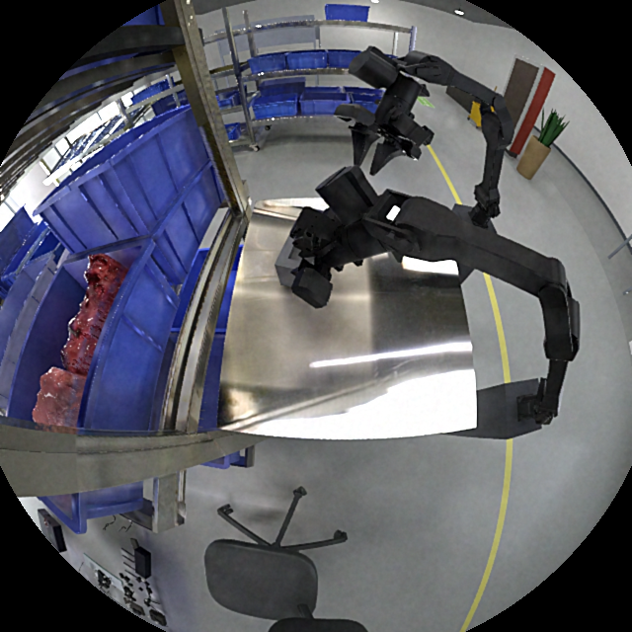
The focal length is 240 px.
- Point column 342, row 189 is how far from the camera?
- 10.1 inches
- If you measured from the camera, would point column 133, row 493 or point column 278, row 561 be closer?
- point column 133, row 493
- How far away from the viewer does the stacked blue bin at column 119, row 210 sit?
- 11.6 inches
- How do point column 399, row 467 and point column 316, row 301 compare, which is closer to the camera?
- point column 316, row 301
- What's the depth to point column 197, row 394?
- 16.4 inches
